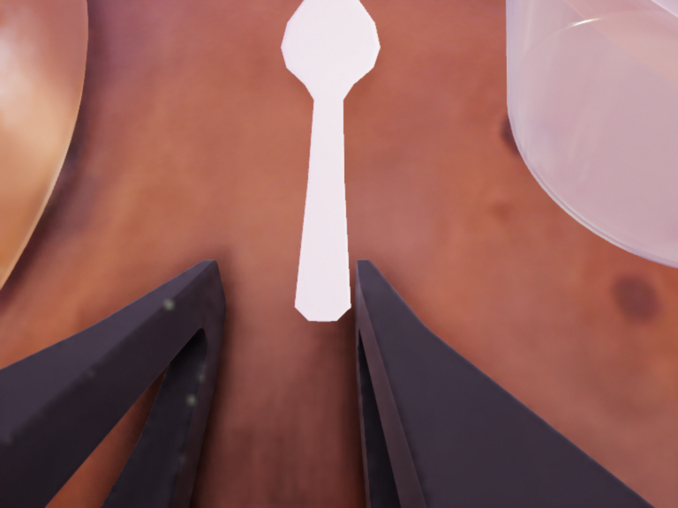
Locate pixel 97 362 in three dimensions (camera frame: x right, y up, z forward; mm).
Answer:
(-28, -12, 47)

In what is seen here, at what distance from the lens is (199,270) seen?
0.080 meters

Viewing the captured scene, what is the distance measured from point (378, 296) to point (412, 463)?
0.035 metres

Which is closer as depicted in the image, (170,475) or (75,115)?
(170,475)

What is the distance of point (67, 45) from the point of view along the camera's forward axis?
10.7 cm

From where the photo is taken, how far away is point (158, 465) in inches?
2.76

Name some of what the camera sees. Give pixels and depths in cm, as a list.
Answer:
- white plastic spoon [336,48]: 12.5 cm

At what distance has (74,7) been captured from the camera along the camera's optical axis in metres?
0.114

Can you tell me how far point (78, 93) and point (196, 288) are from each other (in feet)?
0.240

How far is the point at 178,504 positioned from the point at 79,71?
0.108 meters

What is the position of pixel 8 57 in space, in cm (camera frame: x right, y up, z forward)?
(-6.9, 4.1, 8.6)

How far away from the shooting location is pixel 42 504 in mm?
39

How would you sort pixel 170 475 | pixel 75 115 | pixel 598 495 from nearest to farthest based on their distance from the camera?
1. pixel 598 495
2. pixel 170 475
3. pixel 75 115

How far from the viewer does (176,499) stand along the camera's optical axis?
69 mm

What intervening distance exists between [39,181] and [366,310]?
8.4 cm

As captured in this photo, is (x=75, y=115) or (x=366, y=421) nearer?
(x=366, y=421)

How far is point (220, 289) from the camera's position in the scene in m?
0.091

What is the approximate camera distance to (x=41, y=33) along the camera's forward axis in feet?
0.316
